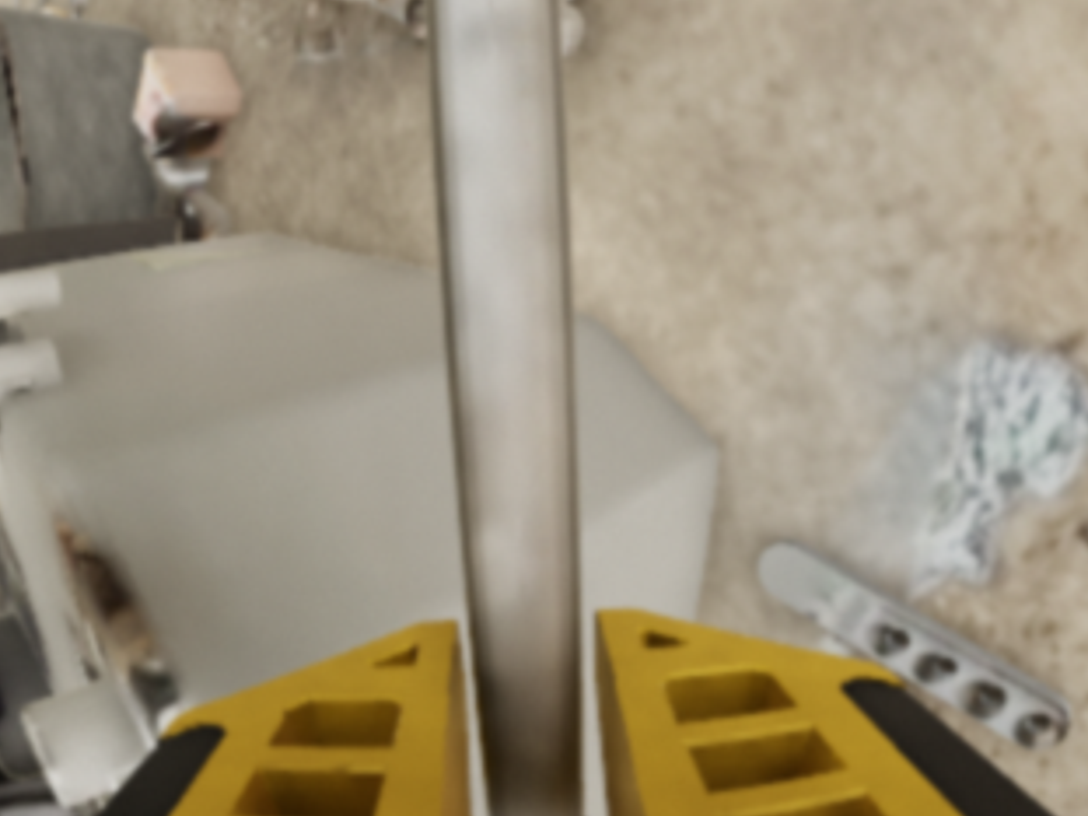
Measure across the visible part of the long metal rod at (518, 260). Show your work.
True size ≈ 1.1 cm
Opposite edges: (440, 265), (573, 257)
Apparent size = sqrt((573 - 440)^2 + (265 - 257)^2) = 133 px
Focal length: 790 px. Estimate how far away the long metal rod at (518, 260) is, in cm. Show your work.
Distance = focal length * true size / apparent size = 790 * 1.1 / 133 = 6.5 cm
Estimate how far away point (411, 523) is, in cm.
21.1
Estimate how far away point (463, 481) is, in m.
0.072
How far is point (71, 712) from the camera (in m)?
0.156
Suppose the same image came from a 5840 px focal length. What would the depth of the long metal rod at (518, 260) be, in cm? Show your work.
Distance = focal length * true size / apparent size = 5840 * 1.1 / 133 = 48.3 cm
